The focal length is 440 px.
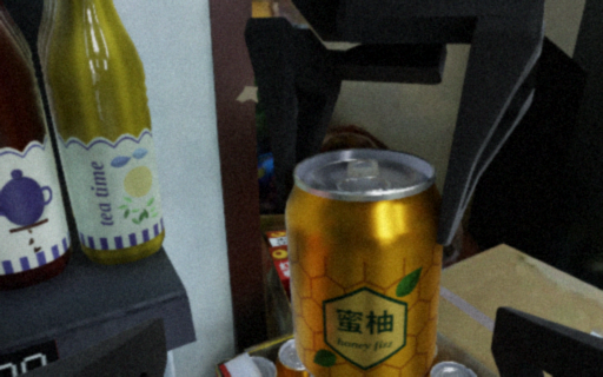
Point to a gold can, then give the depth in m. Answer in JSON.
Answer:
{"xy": [371, 235], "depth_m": 0.152}

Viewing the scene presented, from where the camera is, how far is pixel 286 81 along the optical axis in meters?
0.176

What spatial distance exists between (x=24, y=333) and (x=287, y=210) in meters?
0.180

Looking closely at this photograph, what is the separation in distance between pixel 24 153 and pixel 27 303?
92mm

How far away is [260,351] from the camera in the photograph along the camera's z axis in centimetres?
57.9

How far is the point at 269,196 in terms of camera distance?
128.5 cm

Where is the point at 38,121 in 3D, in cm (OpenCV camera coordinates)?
(-16.1, -4.1, 26.8)

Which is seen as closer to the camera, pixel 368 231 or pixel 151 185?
pixel 368 231

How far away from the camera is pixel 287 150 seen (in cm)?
18.3

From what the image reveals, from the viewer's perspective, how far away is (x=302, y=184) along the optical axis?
0.164 metres

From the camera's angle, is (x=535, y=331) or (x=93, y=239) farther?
(x=93, y=239)

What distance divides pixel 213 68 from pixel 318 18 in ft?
1.296

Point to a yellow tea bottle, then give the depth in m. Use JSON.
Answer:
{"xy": [117, 187], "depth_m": 0.289}

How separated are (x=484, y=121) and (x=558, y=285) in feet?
2.071

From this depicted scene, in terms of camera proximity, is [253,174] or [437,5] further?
[253,174]

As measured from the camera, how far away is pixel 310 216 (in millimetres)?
161

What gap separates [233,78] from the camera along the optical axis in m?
0.596

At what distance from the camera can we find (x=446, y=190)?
0.511ft

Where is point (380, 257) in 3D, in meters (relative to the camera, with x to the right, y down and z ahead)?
(0.028, 0.024, 0.154)
